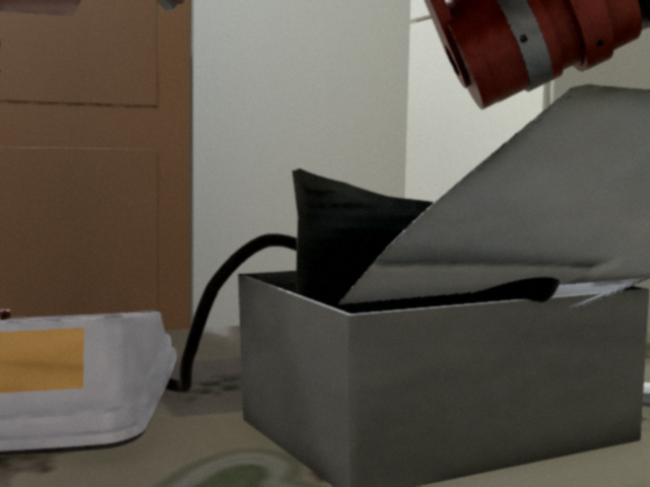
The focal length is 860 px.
measured depth of the spot at (188, 370):
42.3 cm.
straight-line distance the spot at (430, 480) to the grey box at (486, 398):
4.0 cm.
the black air tube at (194, 339) observed depth:
40.9 cm.
depth reading for the white blood pressure monitor at (88, 387):
36.8 cm.
the spot at (538, 36) distance from viewpoint:
44.2 cm.
